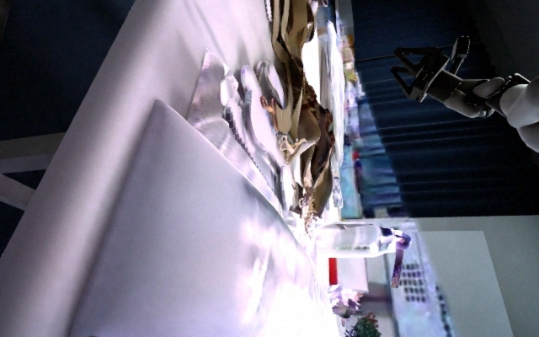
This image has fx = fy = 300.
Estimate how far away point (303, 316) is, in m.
0.312
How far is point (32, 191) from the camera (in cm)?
68.7
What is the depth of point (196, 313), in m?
0.177
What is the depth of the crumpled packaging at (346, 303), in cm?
115.9
